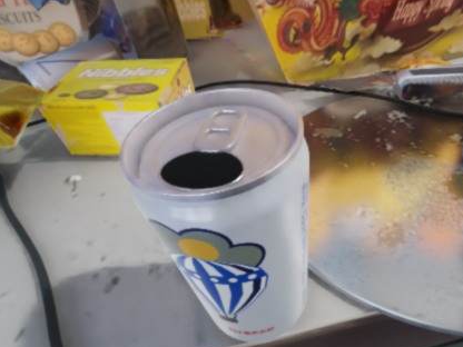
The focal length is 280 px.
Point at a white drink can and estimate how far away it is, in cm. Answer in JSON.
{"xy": [224, 237], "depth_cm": 7.5}
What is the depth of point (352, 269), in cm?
16.7
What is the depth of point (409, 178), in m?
0.212
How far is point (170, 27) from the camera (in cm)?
39.6
